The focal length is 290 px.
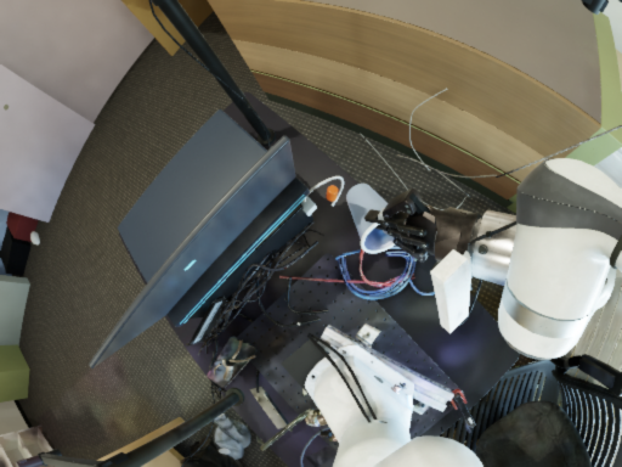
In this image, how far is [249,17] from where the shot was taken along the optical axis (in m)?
0.878

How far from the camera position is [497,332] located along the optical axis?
523 mm

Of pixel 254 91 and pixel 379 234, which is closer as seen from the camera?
pixel 379 234

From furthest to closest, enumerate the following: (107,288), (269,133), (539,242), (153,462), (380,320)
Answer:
(107,288)
(153,462)
(269,133)
(380,320)
(539,242)

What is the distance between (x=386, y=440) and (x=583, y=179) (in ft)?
1.137

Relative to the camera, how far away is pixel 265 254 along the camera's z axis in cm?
60.8

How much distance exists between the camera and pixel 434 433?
507 millimetres

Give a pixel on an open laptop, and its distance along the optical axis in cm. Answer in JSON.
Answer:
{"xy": [182, 223], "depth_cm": 57.4}

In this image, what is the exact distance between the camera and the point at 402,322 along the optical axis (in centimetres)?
57.5

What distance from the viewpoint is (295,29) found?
85.3 cm

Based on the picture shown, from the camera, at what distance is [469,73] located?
2.114ft

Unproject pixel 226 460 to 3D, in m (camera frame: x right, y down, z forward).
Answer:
(-0.435, 1.168, 1.126)

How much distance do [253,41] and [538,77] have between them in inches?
42.56

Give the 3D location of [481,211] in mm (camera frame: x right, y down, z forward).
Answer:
(827, -109, 1232)

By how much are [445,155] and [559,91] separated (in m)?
0.647

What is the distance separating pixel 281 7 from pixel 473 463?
1.143m

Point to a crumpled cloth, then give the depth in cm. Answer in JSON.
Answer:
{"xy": [238, 438], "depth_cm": 119.5}

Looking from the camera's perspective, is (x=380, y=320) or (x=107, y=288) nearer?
(x=380, y=320)

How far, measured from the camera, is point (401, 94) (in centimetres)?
92.7
